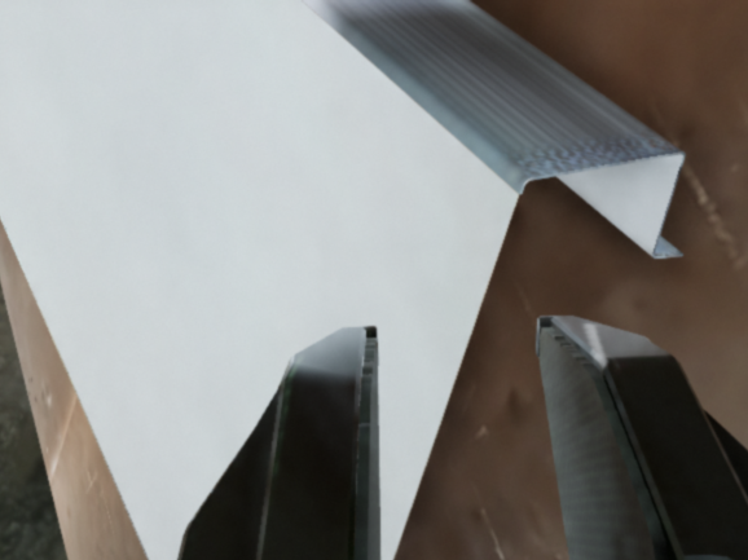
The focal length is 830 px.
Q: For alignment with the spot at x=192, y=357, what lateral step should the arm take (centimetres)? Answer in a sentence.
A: The left/right gap between the gripper fingers and the spot at x=192, y=357 measures 8.6cm to the left.
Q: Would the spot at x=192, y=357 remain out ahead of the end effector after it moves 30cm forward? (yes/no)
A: no
